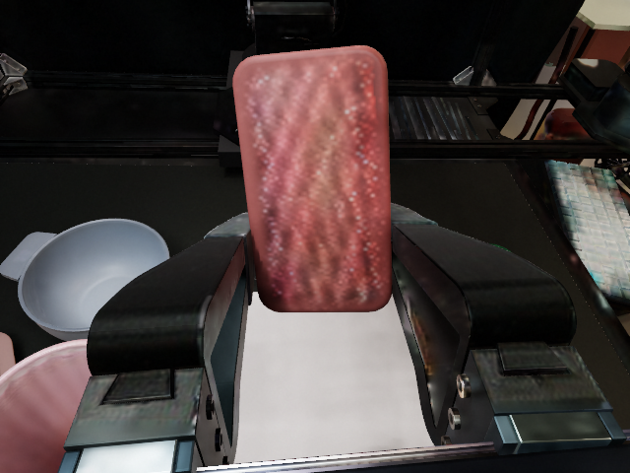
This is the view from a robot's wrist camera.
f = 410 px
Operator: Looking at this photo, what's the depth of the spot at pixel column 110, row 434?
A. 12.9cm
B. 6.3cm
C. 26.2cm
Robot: B. 6.3cm
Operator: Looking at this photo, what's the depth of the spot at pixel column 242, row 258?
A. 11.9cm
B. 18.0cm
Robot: A. 11.9cm
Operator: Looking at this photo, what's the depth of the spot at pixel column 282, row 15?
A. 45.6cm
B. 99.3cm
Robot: A. 45.6cm
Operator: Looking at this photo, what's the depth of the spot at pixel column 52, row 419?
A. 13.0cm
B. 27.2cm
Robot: B. 27.2cm
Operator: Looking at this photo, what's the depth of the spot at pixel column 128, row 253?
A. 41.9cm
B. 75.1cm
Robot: A. 41.9cm
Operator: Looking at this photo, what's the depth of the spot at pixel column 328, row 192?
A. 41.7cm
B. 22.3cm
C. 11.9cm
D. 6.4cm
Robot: C. 11.9cm
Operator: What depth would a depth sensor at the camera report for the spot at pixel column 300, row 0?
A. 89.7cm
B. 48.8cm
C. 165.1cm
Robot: B. 48.8cm
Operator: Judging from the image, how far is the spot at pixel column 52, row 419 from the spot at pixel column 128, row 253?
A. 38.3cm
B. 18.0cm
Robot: B. 18.0cm
